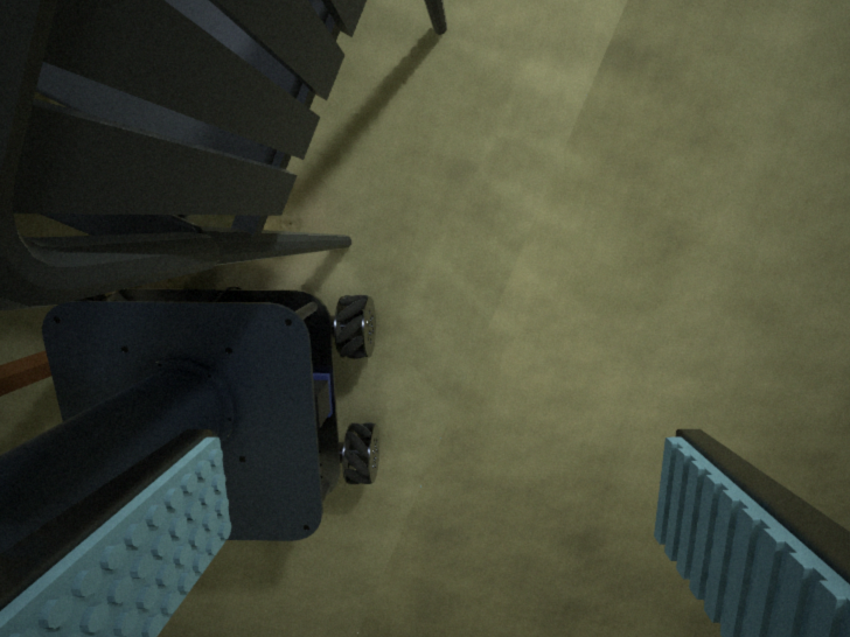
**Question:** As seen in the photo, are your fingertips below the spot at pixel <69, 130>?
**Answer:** yes

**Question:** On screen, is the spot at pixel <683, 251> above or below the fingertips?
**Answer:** above

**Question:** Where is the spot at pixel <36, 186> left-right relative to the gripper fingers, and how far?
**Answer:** 21.5 centimetres to the left

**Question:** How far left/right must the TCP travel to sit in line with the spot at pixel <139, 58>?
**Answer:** 17.7 centimetres to the left

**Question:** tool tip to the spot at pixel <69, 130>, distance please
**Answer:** 27.0 centimetres

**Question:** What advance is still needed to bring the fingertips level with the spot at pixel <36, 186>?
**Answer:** 14.2 centimetres

